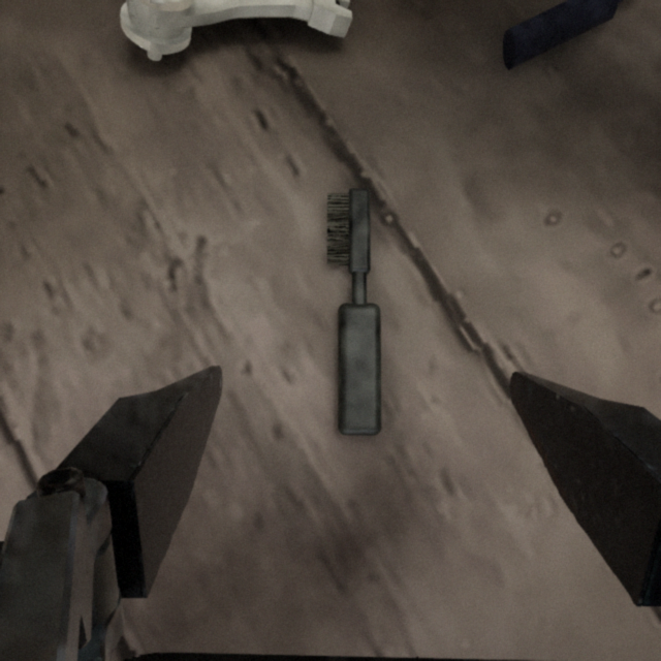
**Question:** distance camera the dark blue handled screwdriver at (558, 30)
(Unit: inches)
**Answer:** about 9 inches

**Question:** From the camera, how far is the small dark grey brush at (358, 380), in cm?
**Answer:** about 20 centimeters

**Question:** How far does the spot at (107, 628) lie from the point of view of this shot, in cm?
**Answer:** about 7 centimeters

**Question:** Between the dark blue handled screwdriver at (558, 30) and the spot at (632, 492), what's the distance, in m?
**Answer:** about 0.21 meters

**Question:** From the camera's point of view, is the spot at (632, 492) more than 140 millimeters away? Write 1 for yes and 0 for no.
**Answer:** 0

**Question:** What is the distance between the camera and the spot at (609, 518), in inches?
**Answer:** about 3 inches

